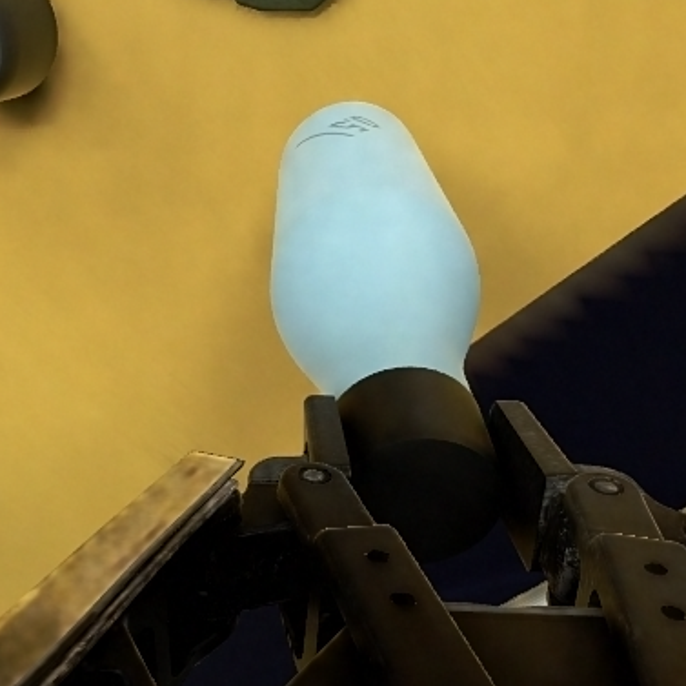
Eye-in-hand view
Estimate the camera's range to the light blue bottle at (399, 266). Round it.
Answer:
21 centimetres.
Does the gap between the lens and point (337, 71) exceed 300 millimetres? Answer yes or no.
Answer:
Yes.
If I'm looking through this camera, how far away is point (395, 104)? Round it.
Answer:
46 centimetres.
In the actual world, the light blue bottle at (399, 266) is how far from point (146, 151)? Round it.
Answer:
31 centimetres.
